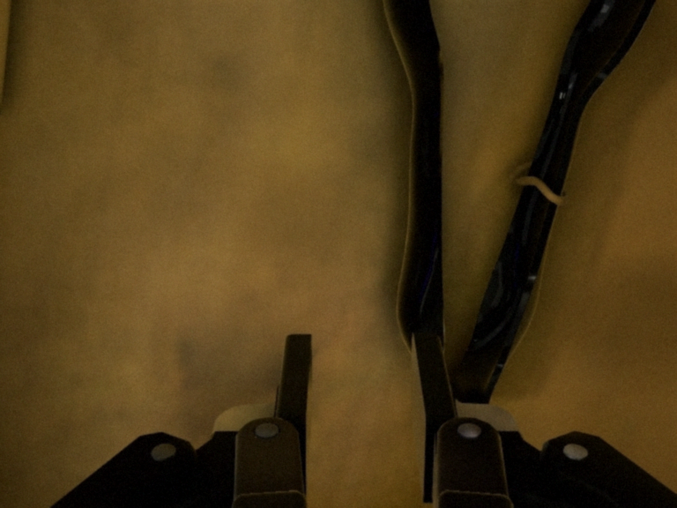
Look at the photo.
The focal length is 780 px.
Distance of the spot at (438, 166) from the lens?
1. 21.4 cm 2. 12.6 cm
1.
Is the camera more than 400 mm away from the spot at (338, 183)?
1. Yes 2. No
2.
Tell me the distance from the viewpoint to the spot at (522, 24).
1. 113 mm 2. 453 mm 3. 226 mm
3.
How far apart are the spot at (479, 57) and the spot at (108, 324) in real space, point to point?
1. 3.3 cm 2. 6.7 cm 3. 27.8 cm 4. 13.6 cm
4.
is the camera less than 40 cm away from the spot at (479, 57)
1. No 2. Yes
2.
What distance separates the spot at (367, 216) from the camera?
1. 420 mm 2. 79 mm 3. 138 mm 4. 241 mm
4.
